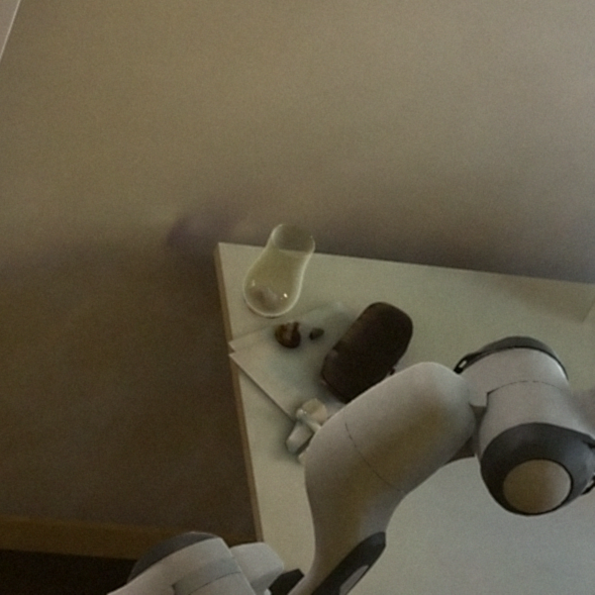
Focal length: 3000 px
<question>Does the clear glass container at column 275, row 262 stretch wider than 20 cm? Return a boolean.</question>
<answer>false</answer>
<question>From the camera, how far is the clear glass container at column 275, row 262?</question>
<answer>approximately 367 cm</answer>
